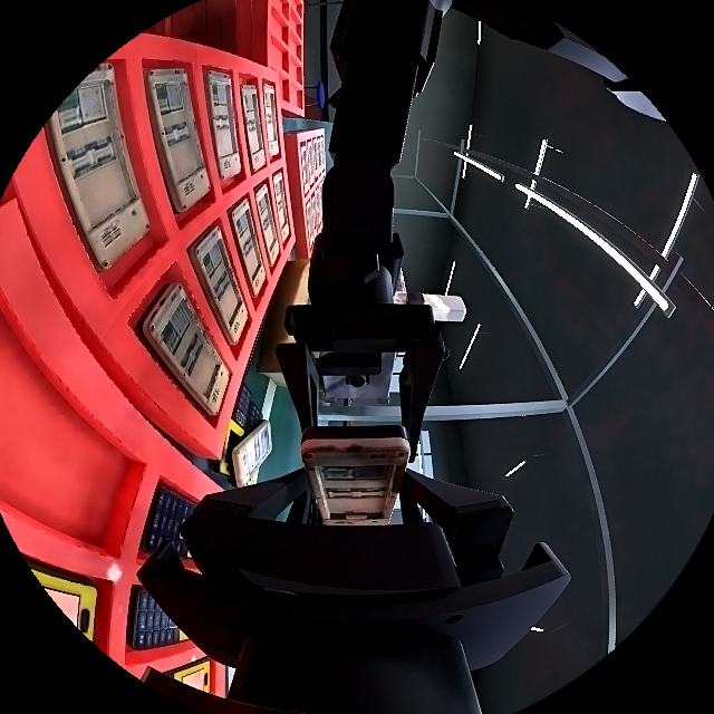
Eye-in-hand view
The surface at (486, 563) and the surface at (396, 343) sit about 5 inches from each other.
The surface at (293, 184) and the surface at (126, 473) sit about 22 inches from each other.
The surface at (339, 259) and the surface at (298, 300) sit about 9 inches from each other.
